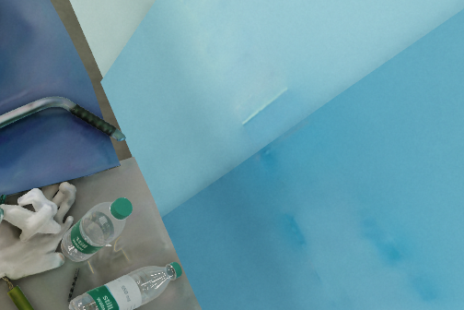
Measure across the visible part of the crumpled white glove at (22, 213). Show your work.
True size ≈ 7.3 cm
Edge pixels: (20, 197), (27, 239)
Size in pixels = √((27 − 20)² + (239 − 197)²) = 43 px
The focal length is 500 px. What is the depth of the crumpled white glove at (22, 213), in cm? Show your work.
Distance from the camera = focal length × true size ÷ size in pixels = 500 × 7.3 ÷ 43 = 84.9 cm
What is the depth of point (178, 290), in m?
0.977
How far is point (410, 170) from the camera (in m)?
1.097
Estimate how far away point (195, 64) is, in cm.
160.7
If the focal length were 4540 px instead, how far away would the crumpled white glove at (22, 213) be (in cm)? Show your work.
Distance from the camera = focal length × true size ÷ size in pixels = 4540 × 7.3 ÷ 43 = 770.7 cm
